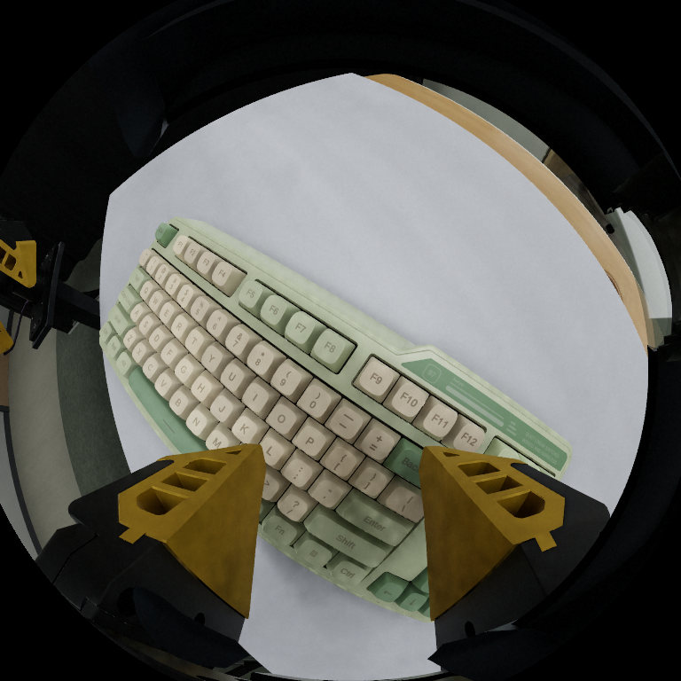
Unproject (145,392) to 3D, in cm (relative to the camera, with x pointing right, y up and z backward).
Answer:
(-13.7, -3.6, -14.5)

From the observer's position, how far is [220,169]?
0.789 feet

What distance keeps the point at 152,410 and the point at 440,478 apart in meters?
0.175

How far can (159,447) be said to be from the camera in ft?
0.535

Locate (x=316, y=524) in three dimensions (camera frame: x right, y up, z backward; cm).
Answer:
(-1.3, -9.9, -11.5)

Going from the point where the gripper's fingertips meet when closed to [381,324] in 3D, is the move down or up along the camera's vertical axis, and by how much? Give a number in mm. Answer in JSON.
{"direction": "up", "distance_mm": 54}

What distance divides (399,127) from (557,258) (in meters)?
0.231

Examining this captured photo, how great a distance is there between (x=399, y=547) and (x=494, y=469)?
96 millimetres

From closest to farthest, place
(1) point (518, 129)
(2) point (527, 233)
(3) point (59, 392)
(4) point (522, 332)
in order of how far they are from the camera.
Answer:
(4) point (522, 332), (2) point (527, 233), (1) point (518, 129), (3) point (59, 392)

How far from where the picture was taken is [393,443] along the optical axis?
4.65 inches

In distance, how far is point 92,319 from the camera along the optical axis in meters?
0.370

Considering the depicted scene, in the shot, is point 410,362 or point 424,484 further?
point 410,362

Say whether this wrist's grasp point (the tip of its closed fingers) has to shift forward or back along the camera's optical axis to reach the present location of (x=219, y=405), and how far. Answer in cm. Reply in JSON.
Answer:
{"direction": "forward", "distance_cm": 4.7}

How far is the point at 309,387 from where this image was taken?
12.9cm

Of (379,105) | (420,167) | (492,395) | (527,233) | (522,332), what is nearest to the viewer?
(492,395)

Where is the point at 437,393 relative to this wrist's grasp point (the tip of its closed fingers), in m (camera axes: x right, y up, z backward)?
(0.050, 0.015, -0.038)

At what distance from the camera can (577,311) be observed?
0.159m

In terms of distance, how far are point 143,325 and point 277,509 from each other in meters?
0.160

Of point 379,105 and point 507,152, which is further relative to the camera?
point 379,105

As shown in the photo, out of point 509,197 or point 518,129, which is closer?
point 509,197

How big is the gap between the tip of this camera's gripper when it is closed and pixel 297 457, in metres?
0.048

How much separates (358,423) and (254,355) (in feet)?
0.217

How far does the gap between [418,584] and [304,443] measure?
0.372 ft

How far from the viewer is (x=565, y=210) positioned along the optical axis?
0.660ft

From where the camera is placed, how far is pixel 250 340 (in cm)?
14.0

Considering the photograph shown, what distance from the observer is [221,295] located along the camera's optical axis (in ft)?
0.515

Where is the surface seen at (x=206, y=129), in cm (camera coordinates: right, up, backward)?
(-21.9, 34.4, -28.5)
